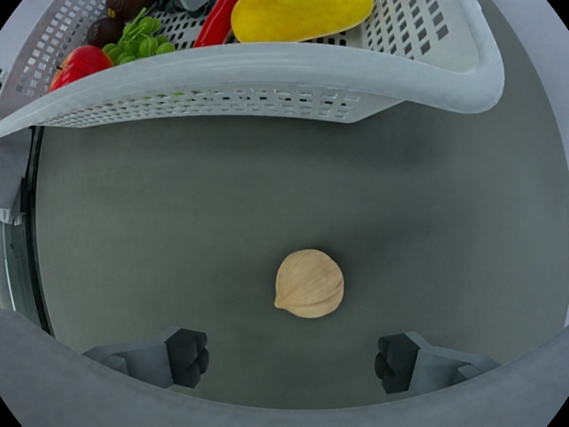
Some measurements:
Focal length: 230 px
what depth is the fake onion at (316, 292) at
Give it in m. About 0.114 metres.
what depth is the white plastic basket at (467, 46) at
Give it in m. About 0.053 metres.
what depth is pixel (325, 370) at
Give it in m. About 0.150 metres.
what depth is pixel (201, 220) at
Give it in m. About 0.162 metres.
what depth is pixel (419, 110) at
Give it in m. About 0.154 metres.
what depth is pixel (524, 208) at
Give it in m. About 0.142 metres.
